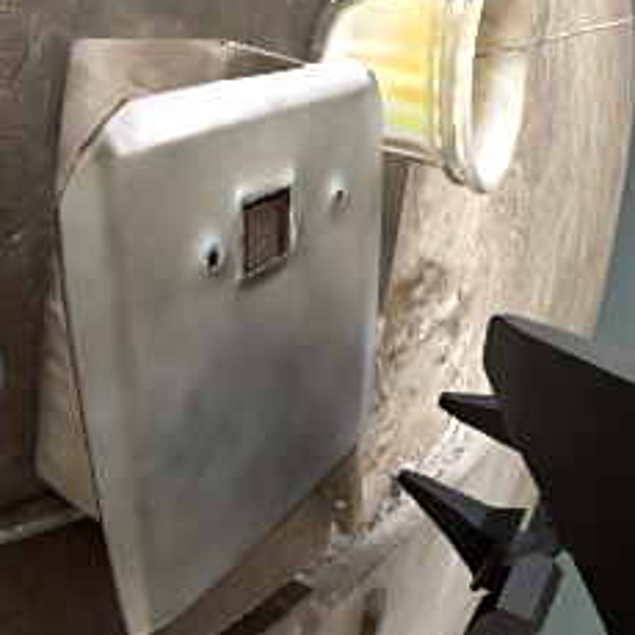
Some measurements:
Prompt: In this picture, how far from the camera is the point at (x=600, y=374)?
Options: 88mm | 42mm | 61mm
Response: 88mm

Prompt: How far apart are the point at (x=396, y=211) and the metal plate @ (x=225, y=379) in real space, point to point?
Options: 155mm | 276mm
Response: 276mm

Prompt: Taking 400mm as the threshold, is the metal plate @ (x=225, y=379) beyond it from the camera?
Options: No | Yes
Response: No

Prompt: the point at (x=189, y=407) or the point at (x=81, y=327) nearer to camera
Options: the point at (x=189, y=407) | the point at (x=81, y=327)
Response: the point at (x=81, y=327)

